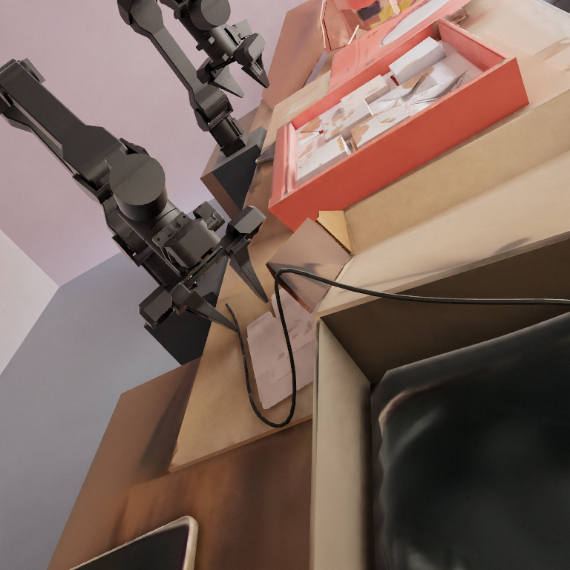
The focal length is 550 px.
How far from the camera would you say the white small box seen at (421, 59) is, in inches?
35.3 inches

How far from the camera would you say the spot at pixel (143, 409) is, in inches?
27.0 inches

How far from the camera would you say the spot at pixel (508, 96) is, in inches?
27.1 inches

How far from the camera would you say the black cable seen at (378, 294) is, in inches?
15.5 inches

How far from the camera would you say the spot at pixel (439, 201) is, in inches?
24.7 inches

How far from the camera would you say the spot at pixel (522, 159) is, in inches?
23.4 inches

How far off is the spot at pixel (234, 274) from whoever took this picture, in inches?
32.4 inches

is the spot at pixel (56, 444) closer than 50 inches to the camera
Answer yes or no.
no

